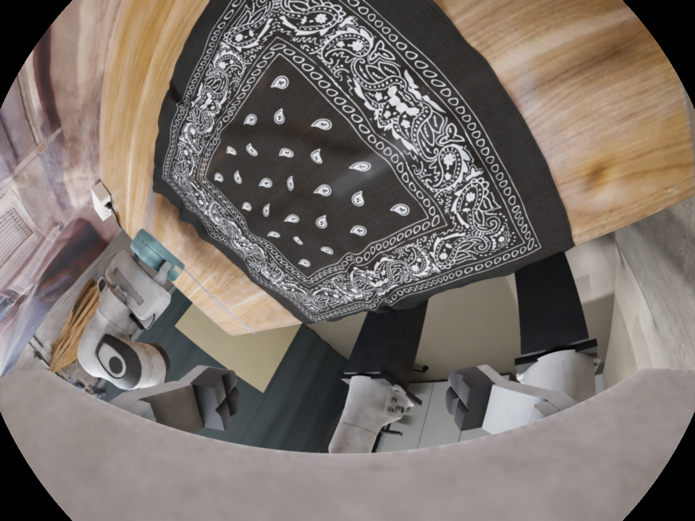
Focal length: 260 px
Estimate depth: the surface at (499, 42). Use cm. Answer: ~14 cm
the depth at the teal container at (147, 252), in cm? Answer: ~38 cm
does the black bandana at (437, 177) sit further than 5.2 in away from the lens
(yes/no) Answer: yes
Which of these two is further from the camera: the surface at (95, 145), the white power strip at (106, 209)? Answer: the white power strip at (106, 209)
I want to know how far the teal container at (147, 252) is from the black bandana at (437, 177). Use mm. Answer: ~484 mm
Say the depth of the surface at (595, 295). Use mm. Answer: ~1101 mm
